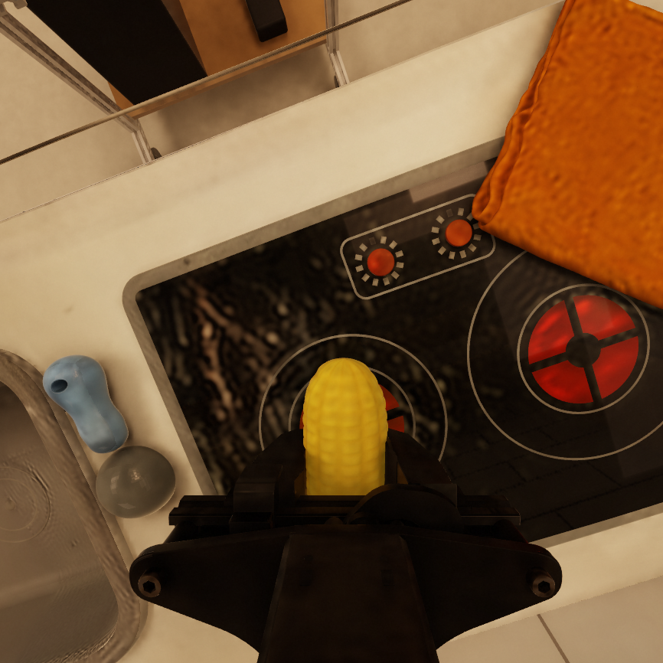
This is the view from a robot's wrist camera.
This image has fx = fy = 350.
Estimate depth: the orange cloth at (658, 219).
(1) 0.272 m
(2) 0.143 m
2
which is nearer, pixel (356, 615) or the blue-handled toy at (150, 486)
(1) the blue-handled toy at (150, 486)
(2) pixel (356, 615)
2
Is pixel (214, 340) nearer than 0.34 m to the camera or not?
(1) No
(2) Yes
2
